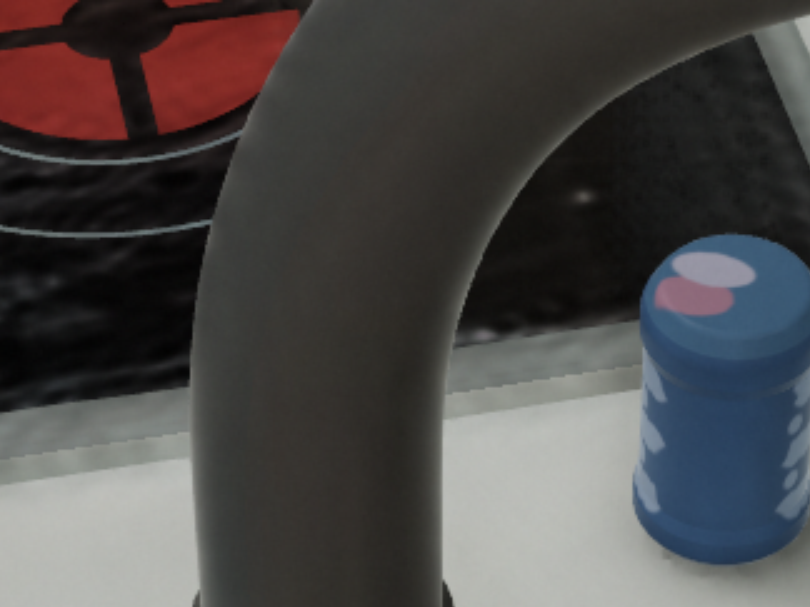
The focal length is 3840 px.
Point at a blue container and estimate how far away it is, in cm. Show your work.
Position in the image: (728, 408)
Edge pixels: (722, 566), (737, 234)
Size in the image = sqrt((737 - 722)**2 + (566 - 234)**2) = 332 px
True size ~ 4.0 cm
Depth = focal length * true size / size in the image = 3840 * 4.0 / 332 = 46.3 cm
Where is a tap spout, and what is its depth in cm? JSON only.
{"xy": [303, 253], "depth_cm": 29.0}
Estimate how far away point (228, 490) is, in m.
0.31
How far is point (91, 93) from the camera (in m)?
0.52
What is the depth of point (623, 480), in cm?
47.2
